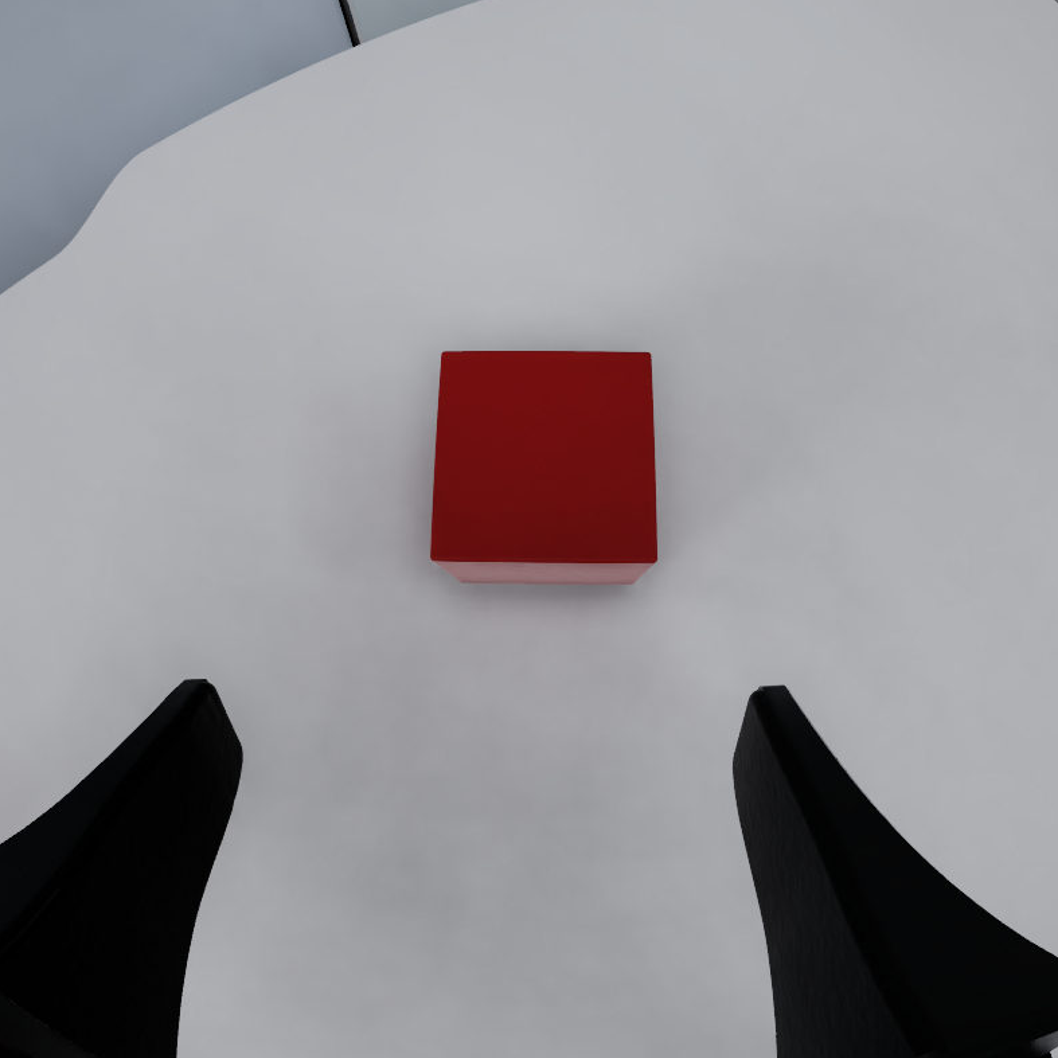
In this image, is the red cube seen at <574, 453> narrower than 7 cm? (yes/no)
Yes.
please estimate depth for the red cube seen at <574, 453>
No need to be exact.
15 cm.
